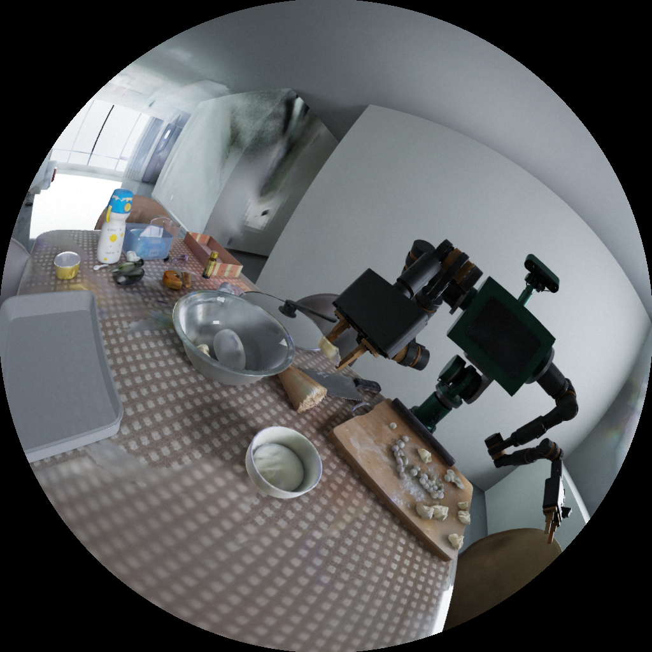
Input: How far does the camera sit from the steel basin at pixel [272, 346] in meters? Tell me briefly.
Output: That's 0.493 metres.
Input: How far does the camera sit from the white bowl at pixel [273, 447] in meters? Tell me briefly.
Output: That's 0.303 metres.
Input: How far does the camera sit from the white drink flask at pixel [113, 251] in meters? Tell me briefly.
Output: That's 0.386 metres.
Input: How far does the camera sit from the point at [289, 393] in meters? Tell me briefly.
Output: That's 0.437 metres.
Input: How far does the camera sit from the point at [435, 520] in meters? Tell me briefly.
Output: That's 0.294 metres.
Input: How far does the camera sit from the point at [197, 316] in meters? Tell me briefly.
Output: That's 0.429 metres.
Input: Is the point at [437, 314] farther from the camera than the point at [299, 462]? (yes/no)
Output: yes
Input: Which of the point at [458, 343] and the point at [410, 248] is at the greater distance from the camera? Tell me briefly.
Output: The point at [410, 248] sits farther back.
